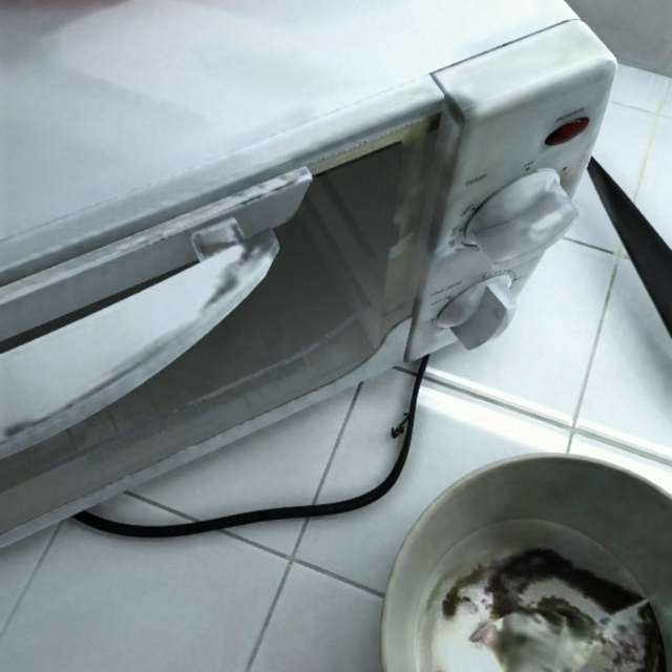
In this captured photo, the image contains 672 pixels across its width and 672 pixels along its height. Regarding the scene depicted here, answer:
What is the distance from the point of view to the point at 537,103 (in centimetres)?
20.5

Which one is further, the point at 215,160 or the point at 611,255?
the point at 611,255

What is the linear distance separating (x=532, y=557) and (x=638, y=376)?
0.378ft

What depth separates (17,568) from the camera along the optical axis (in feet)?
1.117

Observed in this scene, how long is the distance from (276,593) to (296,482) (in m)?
0.053

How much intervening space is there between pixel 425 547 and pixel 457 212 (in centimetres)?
14.3

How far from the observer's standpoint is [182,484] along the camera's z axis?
356 mm

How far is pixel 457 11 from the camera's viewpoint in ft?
0.691

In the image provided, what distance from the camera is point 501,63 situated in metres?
0.202

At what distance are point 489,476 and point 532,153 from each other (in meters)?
0.133

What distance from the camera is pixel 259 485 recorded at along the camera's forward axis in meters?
0.356

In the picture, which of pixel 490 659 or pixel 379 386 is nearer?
pixel 490 659

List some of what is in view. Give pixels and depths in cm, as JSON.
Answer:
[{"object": "black power cord", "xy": [169, 532], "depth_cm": 34.2}, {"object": "black serving spoon", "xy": [651, 244], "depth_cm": 37.4}]

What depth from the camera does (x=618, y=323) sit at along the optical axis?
39.1 cm

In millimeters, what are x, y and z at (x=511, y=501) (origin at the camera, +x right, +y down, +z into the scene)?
(79, 74, 318)

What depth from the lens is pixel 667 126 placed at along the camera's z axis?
447 mm

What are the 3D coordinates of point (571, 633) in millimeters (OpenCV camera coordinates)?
(107, 135, 322)

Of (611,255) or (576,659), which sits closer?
(576,659)
